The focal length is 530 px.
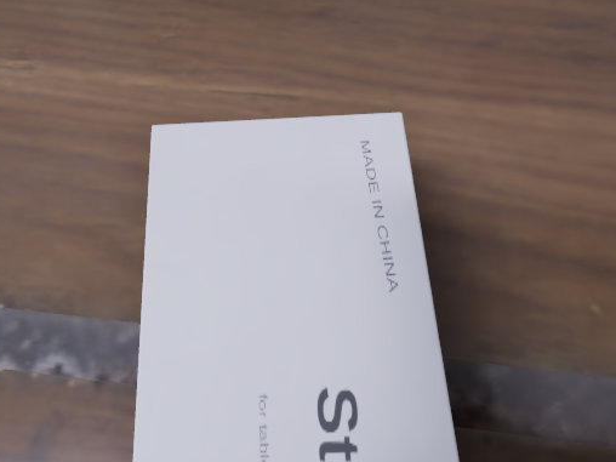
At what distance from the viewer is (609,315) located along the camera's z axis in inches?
6.22

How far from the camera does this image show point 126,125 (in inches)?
7.02

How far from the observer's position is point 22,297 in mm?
155

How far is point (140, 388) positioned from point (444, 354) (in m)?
0.09

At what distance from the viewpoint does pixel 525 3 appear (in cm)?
20.1

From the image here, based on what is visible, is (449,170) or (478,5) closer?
(449,170)

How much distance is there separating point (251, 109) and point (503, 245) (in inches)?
3.60

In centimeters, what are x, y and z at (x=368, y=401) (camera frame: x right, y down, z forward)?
(1.1, 3.1, 9.9)

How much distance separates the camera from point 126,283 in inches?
6.20

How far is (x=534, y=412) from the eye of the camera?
14.7 cm

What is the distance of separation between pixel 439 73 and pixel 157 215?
0.394 ft

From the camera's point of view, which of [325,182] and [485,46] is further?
[485,46]

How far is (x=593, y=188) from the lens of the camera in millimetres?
173

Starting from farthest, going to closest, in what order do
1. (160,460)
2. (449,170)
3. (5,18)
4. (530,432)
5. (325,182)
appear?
(5,18) > (449,170) > (530,432) > (325,182) > (160,460)

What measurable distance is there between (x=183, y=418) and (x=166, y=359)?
0.01 m

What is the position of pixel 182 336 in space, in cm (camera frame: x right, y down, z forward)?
(-2.5, 2.1, 10.2)

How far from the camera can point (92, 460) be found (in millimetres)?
139
